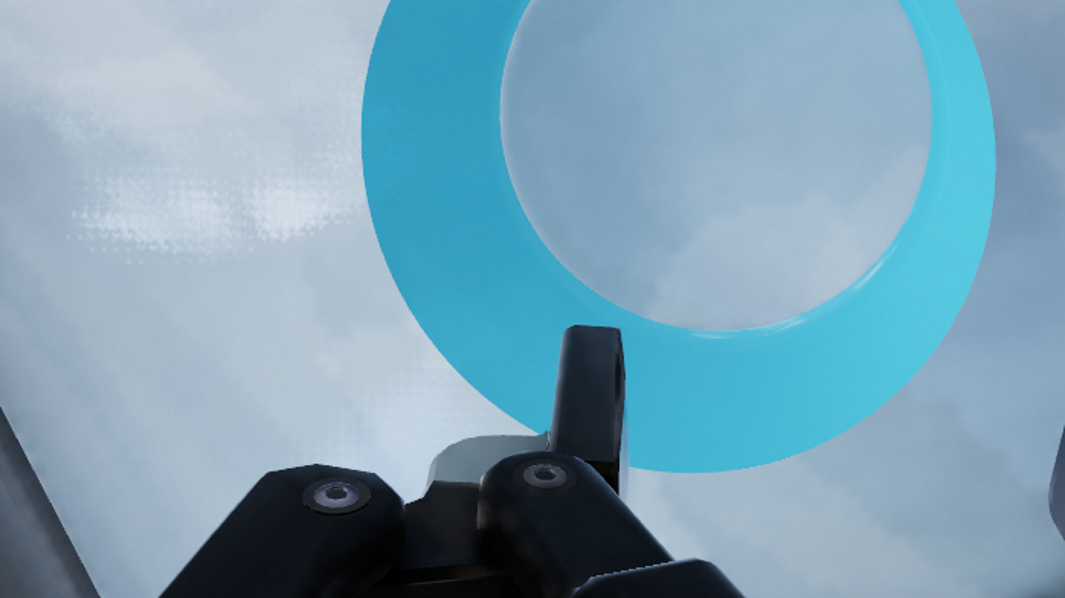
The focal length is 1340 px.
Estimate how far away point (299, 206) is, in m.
0.320
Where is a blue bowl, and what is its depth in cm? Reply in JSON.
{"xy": [684, 398], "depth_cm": 28.3}
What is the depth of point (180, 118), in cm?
32.2
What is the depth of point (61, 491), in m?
0.385
